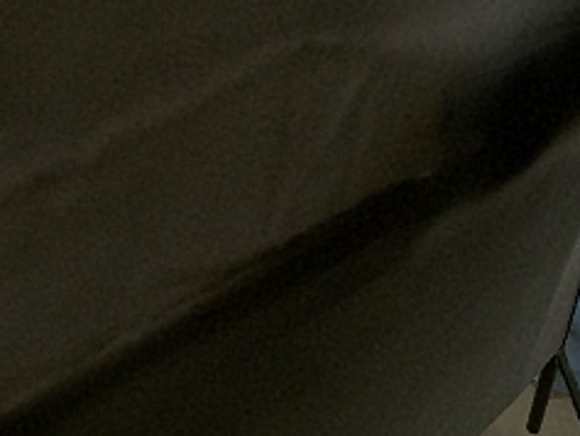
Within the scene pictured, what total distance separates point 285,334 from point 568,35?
20.5 cm

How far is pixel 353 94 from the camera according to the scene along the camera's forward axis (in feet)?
0.732

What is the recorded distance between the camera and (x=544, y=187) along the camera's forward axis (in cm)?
37.4

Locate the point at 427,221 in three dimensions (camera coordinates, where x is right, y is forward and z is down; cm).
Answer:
(7.3, 28.8, 0.2)

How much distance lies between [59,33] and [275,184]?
9.3 cm

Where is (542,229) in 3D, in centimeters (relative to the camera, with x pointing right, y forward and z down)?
(19.6, 42.0, 0.8)

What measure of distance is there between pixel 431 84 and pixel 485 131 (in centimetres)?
5.4

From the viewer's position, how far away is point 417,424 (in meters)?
0.504

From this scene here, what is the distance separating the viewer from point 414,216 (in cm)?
28.2

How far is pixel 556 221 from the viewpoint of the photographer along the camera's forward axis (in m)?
0.431

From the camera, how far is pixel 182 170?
201 mm

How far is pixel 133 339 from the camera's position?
22.3cm

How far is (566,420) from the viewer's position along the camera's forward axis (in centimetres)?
103.8

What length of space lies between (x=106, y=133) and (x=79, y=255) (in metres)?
0.043

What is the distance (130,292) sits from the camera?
213mm

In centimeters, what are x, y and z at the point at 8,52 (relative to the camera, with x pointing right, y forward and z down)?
(-7.5, 16.0, -4.5)

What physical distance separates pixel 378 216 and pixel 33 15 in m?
0.166
